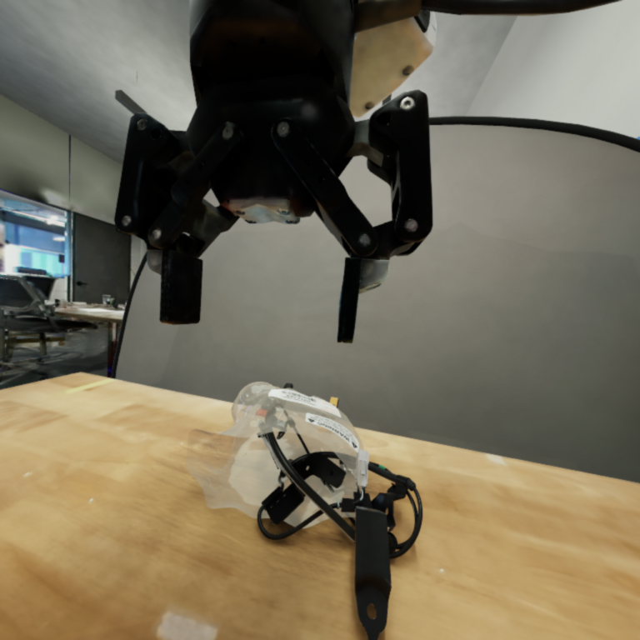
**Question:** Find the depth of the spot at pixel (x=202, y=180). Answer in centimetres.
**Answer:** 10.0

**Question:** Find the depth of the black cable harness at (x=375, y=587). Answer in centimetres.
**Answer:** 16.8

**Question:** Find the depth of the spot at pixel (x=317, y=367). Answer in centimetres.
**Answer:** 74.1

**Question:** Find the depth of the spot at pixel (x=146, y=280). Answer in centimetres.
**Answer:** 93.2

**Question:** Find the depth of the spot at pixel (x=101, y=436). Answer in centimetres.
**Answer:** 34.2

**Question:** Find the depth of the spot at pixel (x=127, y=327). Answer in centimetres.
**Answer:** 96.4

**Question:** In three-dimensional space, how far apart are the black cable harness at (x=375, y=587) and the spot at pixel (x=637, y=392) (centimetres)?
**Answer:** 79.9

